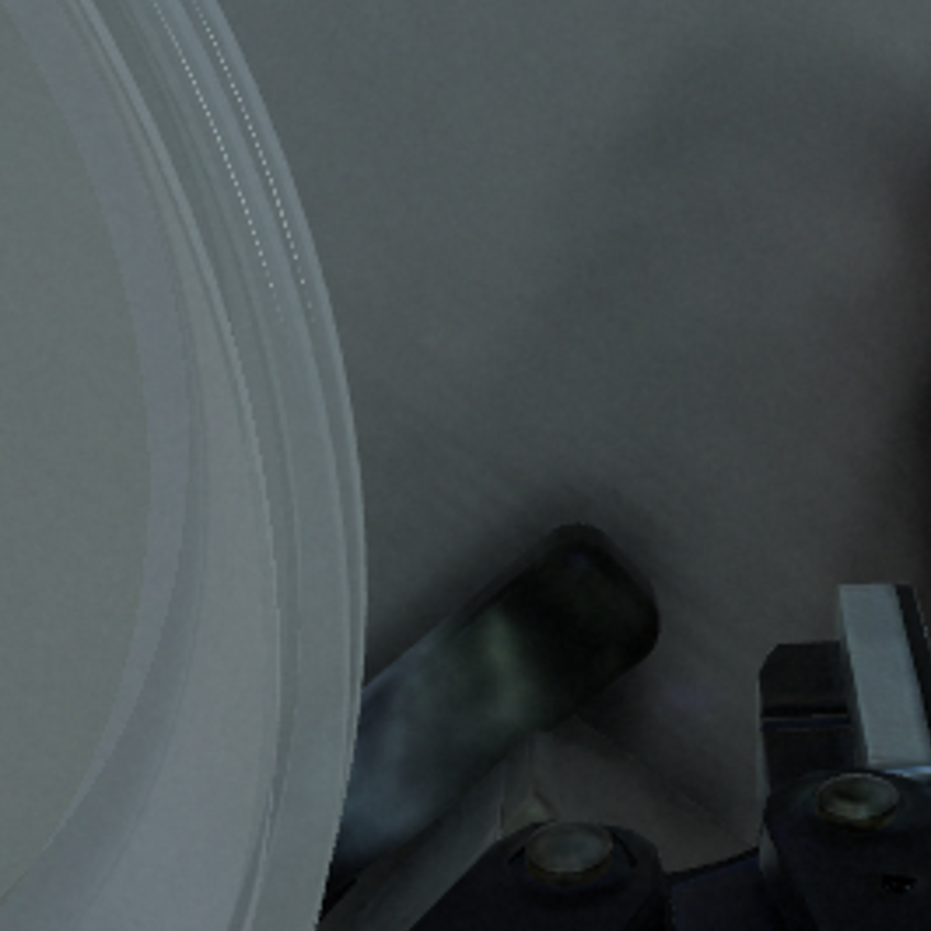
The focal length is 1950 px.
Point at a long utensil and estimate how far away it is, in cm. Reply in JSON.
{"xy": [481, 677], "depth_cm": 24.9}
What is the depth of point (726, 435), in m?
0.256
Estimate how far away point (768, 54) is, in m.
0.240
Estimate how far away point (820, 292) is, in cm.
25.0
